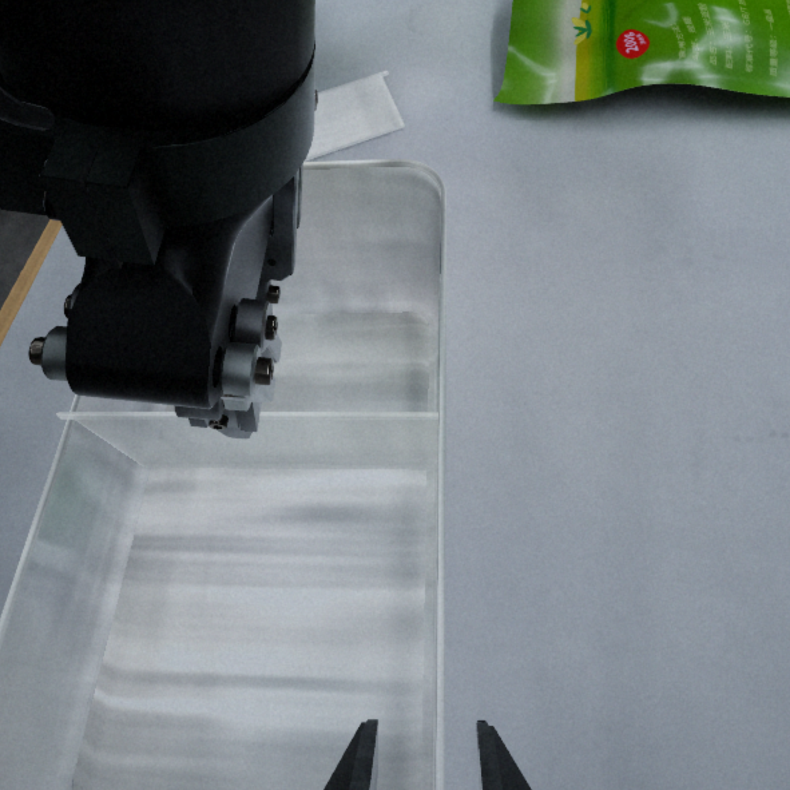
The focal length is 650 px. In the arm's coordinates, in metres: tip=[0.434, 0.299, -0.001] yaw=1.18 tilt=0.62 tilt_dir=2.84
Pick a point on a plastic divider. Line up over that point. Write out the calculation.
Plastic divider: pixel (309, 443)
Going straight down, the gripper lands at: (434, 730)
Error right in the picture ≈ -0.049 m
Error up in the picture ≈ 0.095 m
Picture right, in the arm's axes = (cos(yaw), sin(yaw)) = (cos(1.18), sin(1.18)) = (0.381, 0.925)
Picture up, in the arm's axes = (-sin(yaw), cos(yaw)) = (-0.925, 0.381)
Move = error right × picture right + error up × picture up = -0.049 × (0.381, 0.925) + 0.095 × (-0.925, 0.381) = (-0.107, -0.009) m
Target = tip + move = (0.434, 0.299) + (-0.107, -0.009) = (0.327, 0.290) m
Distance to move = √((-0.107)² + (-0.009)²) = 0.107 m
Lined up to begin with (within 0.02 m)? 0.107 ≥ 0.02, so no
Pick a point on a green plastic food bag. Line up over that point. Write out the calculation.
Green plastic food bag: pixel (701, 19)
Going straight down, the gripper lands at: (434, 730)
Error right in the picture ≈ 0.151 m
Error up in the picture ≈ 0.337 m
Picture right, in the arm's axes = (cos(yaw), sin(yaw)) = (cos(1.18), sin(1.18)) = (0.381, 0.925)
Picture up, in the arm's axes = (-sin(yaw), cos(yaw)) = (-0.925, 0.381)
Move = error right × picture right + error up × picture up = 0.151 × (0.381, 0.925) + 0.337 × (-0.925, 0.381) = (-0.254, 0.268) m
Target = tip + move = (0.434, 0.299) + (-0.254, 0.268) = (0.180, 0.567) m
Distance to move = √((-0.254)² + 0.268²) = 0.369 m
Lined up to begin with (within 0.02 m)? 0.369 ≥ 0.02, so no
